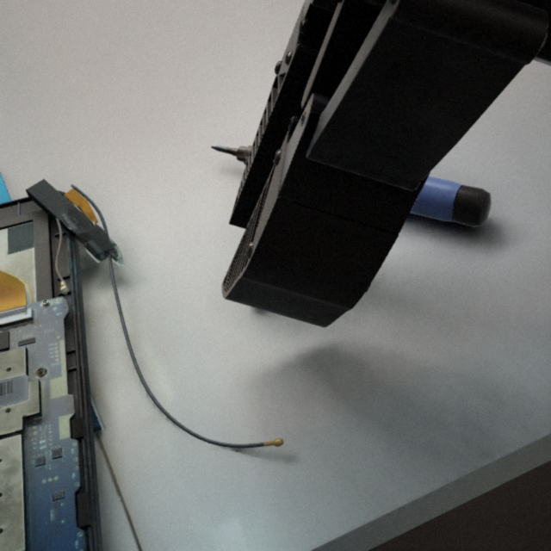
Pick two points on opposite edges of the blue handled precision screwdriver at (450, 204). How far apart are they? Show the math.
Real size ≈ 1.2 cm
Endpoints: (447, 221), (456, 182)
Apparent size = √((456 − 447)² + (221 − 182)²) = 40 px
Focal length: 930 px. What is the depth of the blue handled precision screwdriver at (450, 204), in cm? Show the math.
Distance from the camera = focal length × real size / apparent size = 930 × 1.2 / 40 = 27.9 cm
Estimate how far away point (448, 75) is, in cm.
15.0
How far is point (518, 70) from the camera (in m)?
0.146
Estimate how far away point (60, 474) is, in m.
0.229
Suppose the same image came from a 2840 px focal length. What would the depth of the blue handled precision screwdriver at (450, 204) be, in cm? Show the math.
Distance from the camera = focal length × real size / apparent size = 2840 × 1.2 / 40 = 85.2 cm
